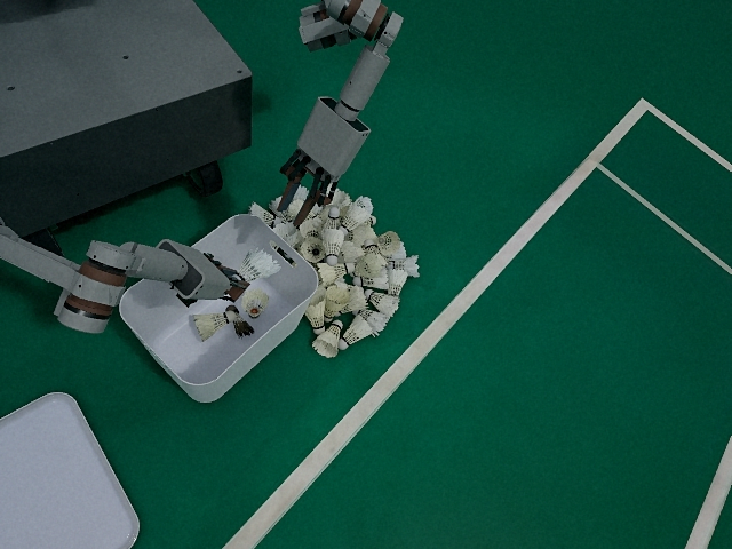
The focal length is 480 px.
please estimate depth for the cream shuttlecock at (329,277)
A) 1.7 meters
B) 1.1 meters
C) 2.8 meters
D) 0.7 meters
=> B) 1.1 meters
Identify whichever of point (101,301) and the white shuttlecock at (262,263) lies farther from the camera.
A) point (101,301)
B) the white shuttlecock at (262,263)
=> B) the white shuttlecock at (262,263)
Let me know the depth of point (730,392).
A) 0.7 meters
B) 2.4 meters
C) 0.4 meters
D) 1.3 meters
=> D) 1.3 meters
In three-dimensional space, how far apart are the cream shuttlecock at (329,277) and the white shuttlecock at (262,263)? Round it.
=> 0.3 meters.
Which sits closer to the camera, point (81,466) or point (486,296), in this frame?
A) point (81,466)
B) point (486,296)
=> A) point (81,466)
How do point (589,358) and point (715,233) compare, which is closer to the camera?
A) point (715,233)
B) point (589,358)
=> B) point (589,358)
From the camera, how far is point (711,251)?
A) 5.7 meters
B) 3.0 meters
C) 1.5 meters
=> C) 1.5 meters
